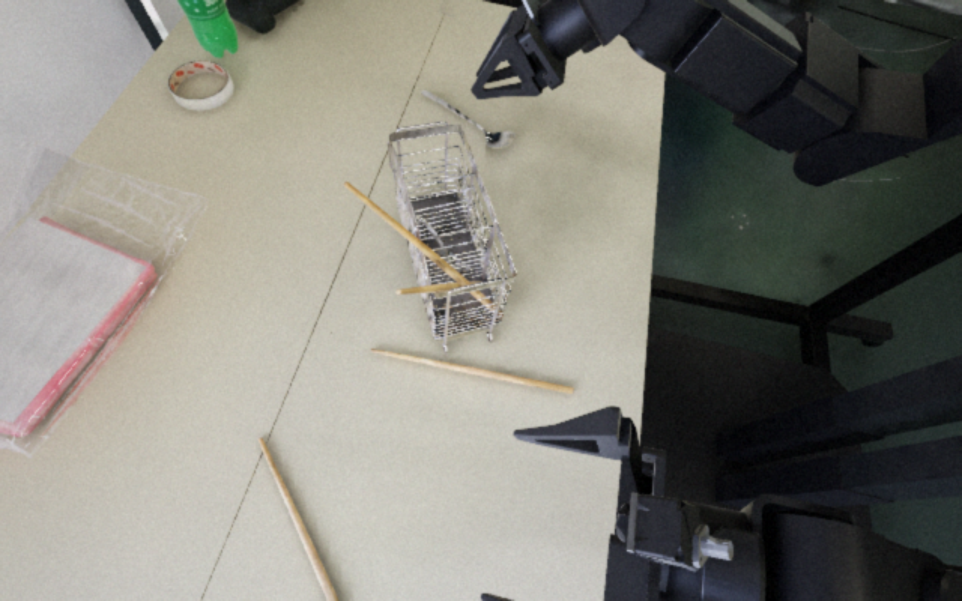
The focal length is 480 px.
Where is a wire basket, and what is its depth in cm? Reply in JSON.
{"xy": [438, 304], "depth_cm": 56.5}
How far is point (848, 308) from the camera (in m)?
1.308
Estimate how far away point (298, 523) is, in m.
0.467
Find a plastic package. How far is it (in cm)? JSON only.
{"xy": [62, 311], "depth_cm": 52.0}
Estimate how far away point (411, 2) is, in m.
0.840
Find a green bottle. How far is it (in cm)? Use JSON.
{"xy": [214, 30], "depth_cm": 69.8}
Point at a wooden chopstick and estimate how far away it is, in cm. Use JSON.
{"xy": [436, 260], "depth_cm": 44.8}
